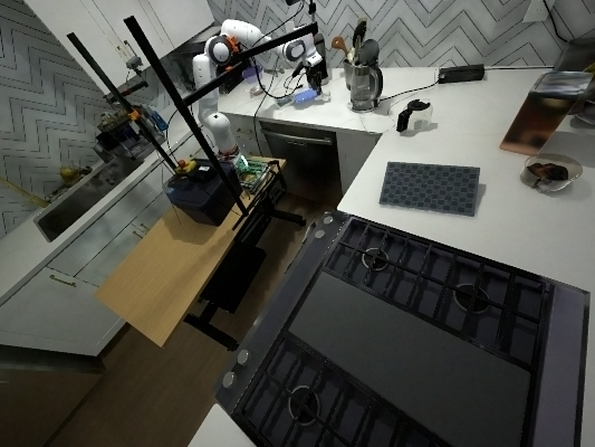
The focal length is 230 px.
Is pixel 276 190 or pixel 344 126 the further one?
pixel 276 190

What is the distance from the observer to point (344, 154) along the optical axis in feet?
4.703

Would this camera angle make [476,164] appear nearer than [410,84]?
Yes

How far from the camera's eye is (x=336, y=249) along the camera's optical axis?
86.0 cm

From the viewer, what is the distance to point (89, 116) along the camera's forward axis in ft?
5.370

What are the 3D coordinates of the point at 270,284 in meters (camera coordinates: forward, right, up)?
(1.826, -0.225, -0.489)

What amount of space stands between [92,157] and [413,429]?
245.5 centimetres

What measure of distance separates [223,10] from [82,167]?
1.643 meters

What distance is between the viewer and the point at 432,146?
1.043 meters

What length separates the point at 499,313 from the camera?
2.137 feet

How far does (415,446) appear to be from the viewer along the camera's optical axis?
0.538m

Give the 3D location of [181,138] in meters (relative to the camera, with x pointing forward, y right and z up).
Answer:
(1.645, -0.867, 0.629)

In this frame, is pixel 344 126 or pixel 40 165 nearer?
pixel 344 126

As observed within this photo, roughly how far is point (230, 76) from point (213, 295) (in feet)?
4.400

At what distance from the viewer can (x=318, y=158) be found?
158.8 centimetres

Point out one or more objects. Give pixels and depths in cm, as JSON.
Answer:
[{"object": "chequered board", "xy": [456, 196], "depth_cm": 85.0}, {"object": "tall rectangular container", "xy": [528, 126], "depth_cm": 84.8}, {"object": "glass kettle", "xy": [366, 78], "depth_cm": 116.6}, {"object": "dishwasher door", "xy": [304, 154], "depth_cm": 164.1}, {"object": "black power strip", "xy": [478, 75], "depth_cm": 120.9}]

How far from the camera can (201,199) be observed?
1.152 m

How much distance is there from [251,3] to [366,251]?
6.400 feet
